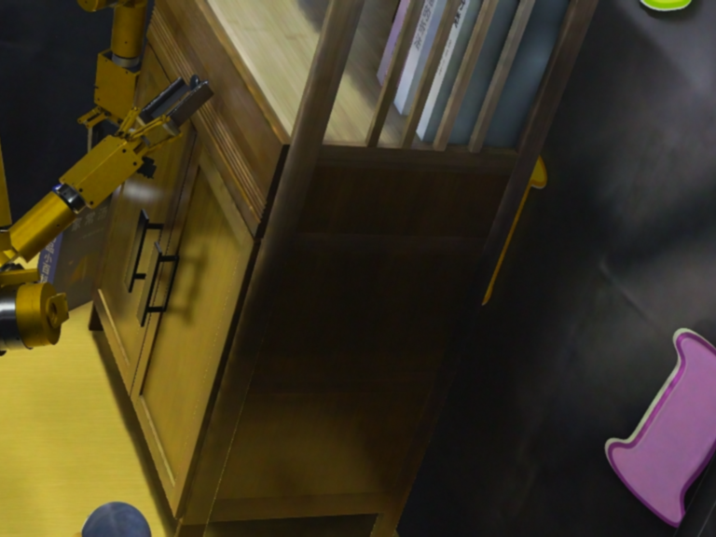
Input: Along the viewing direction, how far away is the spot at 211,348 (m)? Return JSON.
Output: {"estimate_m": 2.21}
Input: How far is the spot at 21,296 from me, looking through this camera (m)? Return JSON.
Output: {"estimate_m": 1.84}
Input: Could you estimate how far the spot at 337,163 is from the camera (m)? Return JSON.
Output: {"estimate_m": 2.03}
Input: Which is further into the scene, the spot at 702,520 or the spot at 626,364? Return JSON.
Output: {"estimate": "spot at 626,364"}
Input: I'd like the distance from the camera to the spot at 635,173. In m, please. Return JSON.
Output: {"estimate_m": 2.23}
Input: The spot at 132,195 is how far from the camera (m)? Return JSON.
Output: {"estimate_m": 2.54}
